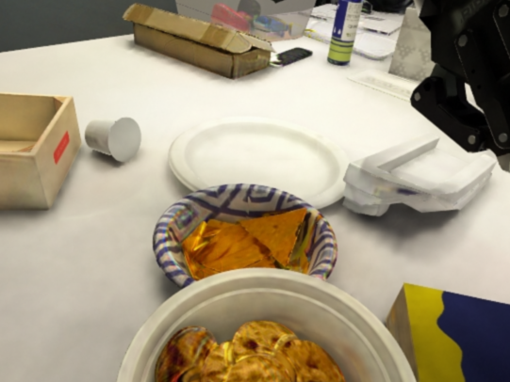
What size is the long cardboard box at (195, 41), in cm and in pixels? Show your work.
Physical span: about 29.9 cm
Edges: (122, 17), (269, 66)
Span in pixels = sqrt((269 - 122)^2 + (66 - 17)^2) = 155 px
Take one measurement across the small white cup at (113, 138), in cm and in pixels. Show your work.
Physical span: about 4.4 cm
Edges: (113, 118), (113, 157)
Span in pixels = 157 - 118 = 39 px
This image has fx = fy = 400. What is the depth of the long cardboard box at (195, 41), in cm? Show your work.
Depth = focal length * physical span / span in pixels = 400 * 29.9 / 155 = 77.2 cm
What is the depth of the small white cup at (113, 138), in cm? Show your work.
Depth = focal length * physical span / span in pixels = 400 * 4.4 / 39 = 45.1 cm
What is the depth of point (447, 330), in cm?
26.2
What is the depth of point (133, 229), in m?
0.371
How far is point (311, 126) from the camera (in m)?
0.602
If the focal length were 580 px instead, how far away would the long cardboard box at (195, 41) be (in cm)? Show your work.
Depth = focal length * physical span / span in pixels = 580 * 29.9 / 155 = 111.9 cm
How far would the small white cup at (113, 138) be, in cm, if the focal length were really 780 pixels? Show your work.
Depth = focal length * physical span / span in pixels = 780 * 4.4 / 39 = 88.0 cm
